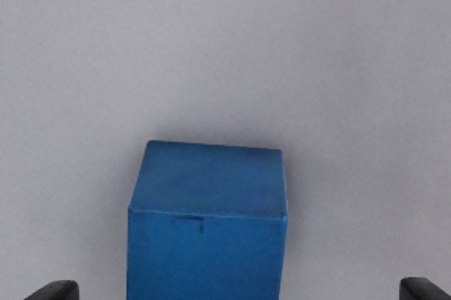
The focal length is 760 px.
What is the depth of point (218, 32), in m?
0.258
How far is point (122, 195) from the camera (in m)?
0.286
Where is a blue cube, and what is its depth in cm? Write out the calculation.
Location: (218, 280)
Opposite edges: (126, 237), (284, 247)
Size in the image = √((284 − 126)² + (247 − 237)²) = 158 px
Real size ≈ 4.9 cm
Depth = focal length × real size / size in the image = 760 × 4.9 / 158 = 23.6 cm
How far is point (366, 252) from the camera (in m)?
0.296
